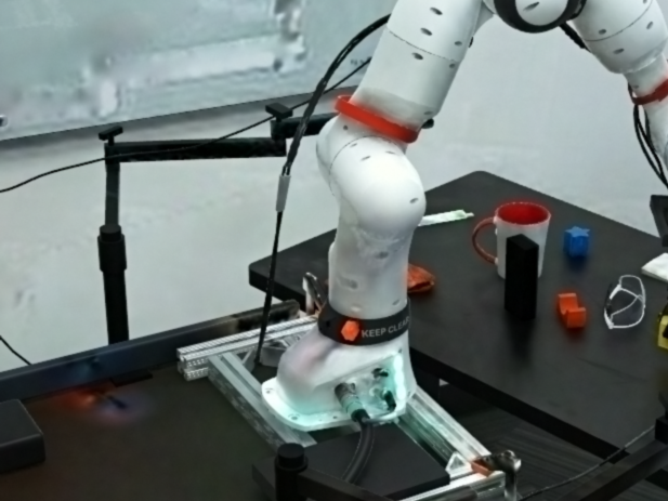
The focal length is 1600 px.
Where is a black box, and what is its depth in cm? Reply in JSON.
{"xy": [524, 275], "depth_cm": 251.1}
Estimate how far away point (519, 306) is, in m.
2.55
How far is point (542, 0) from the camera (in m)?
1.99
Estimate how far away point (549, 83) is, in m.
3.52
